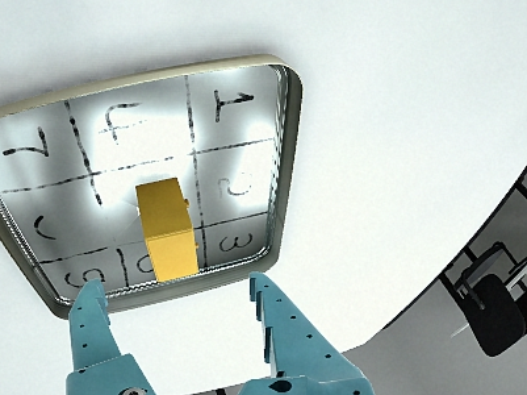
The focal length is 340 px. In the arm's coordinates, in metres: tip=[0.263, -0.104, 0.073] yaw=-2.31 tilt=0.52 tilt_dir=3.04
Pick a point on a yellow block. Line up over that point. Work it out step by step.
Yellow block: at (168, 240)
Spot straight below the gripper: (174, 168)
Gap right in the image ≈ -0.012 m
Gap up in the image ≈ -0.009 m
Image right, in the arm's axes = (cos(yaw), sin(yaw)) = (cos(-2.31), sin(-2.31)) = (-0.674, -0.739)
Image up, in the arm's axes = (-sin(yaw), cos(yaw)) = (0.739, -0.674)
Move = gap right * image right + gap up * image up = -0.012 * (-0.674, -0.739) + (-0.009) * (0.739, -0.674) = (0.001, 0.015) m
New position = tip + move = (0.263, -0.104) + (0.001, 0.015) = (0.264, -0.089) m
Length of the move = sqrt(0.001^2 + 0.015^2) = 0.015 m
Lined up before the move (within 0.02 m)? 0.015 < 0.02, so yes
